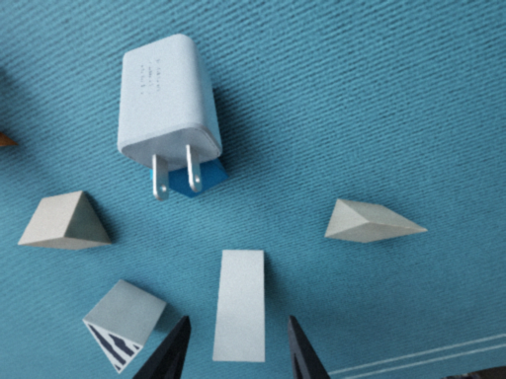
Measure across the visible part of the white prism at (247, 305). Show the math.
Real size ≈ 2.9 cm
Endpoints: (217, 305), (264, 305)
Size in pixels = 264 - 217 = 47 px
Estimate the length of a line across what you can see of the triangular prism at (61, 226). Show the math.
Real size ≈ 3.4 cm
Endpoints: (56, 195), (65, 248)
Size in pixels = sqrt((65 - 56)^2 + (248 - 195)^2) = 54 px
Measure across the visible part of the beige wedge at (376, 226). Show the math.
Real size ≈ 2.2 cm
Endpoints: (374, 240), (380, 205)
Size in pixels = sqrt((380 - 374)^2 + (240 - 205)^2) = 36 px
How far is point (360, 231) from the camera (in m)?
0.085
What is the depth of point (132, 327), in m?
0.106
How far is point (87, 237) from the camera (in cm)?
9.6
